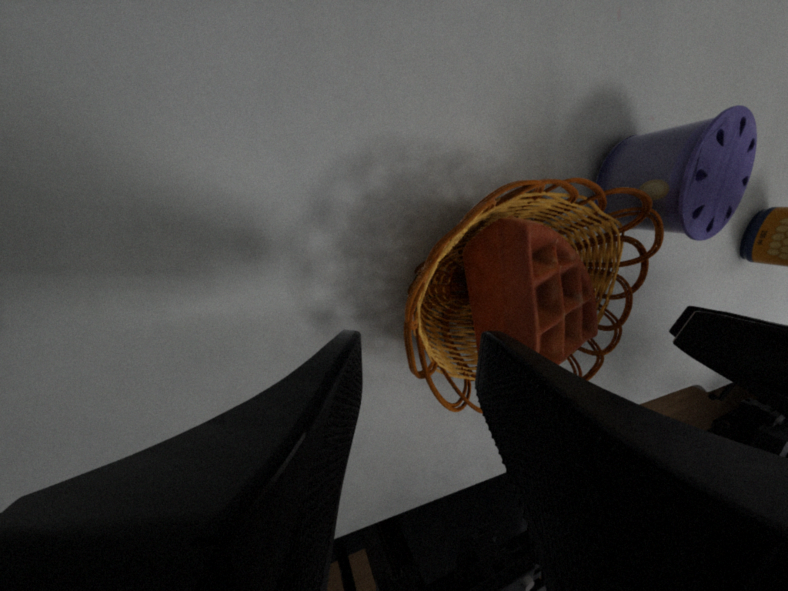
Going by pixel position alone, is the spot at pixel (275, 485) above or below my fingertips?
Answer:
below
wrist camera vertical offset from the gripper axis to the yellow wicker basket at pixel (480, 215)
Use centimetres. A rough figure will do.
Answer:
up by 4
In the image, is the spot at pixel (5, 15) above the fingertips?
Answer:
yes
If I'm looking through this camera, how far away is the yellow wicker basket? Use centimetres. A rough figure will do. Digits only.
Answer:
13
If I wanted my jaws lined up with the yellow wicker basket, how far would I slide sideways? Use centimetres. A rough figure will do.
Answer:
right by 3
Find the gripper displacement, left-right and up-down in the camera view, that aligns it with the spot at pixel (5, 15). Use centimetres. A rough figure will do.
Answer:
left by 12 / up by 10
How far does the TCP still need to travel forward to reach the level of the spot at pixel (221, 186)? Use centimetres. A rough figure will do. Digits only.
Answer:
5
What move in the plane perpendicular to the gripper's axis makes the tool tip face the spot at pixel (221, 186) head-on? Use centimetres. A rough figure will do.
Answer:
left by 8 / up by 5
